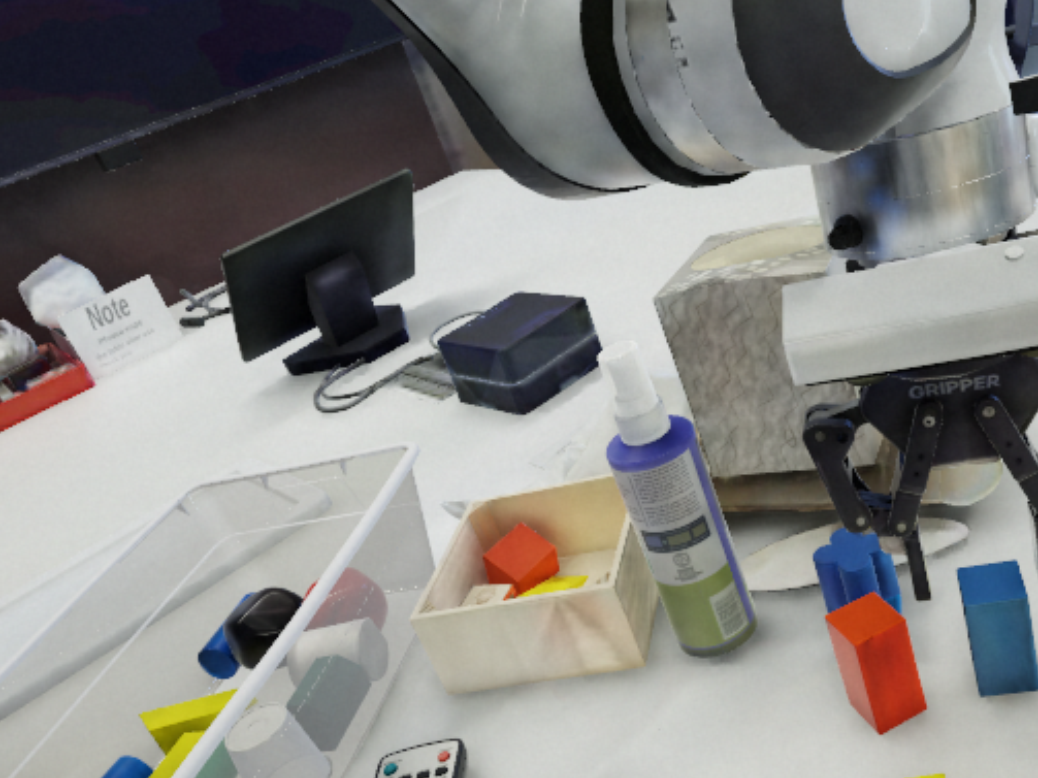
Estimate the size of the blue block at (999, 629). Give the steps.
Physical size ≈ 6.6 cm
Endpoints: (988, 563), (1011, 693)
Size in the image = √((1011 − 988)² + (693 − 563)²) = 132 px
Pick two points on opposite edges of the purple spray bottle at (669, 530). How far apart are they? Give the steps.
Physical size ≈ 4.9 cm
Endpoints: (640, 541), (722, 513)
Size in the image = √((722 − 640)² + (541 − 513)²) = 87 px
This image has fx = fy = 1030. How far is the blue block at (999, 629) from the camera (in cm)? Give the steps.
Depth = focal length × physical size / size in the image = 1030 × 6.6 / 132 = 51.5 cm
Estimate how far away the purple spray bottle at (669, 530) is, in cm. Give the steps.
Depth = focal length × physical size / size in the image = 1030 × 4.9 / 87 = 58.0 cm
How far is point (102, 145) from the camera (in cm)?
171.5
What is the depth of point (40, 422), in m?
1.474
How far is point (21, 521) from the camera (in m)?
1.144
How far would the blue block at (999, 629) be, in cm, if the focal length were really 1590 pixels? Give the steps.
Depth = focal length × physical size / size in the image = 1590 × 6.6 / 132 = 79.5 cm
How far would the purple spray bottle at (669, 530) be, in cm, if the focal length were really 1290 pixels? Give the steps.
Depth = focal length × physical size / size in the image = 1290 × 4.9 / 87 = 72.7 cm
